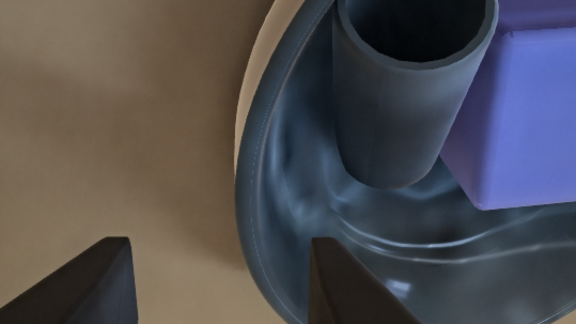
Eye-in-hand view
Which is nearest the camera out of the point at x=320, y=106 and the point at x=110, y=299?
the point at x=110, y=299
I'd like the distance from the camera to the point at x=288, y=64. [millimetres]
100 mm
Judge whether the point at x=352, y=240 lies more than 300 mm away from the camera.
no
Seen from the camera, which is farther off, the point at x=286, y=277 or the point at x=456, y=304?
the point at x=456, y=304
Find the depth of the point at x=573, y=194. [millimetres]
130 mm
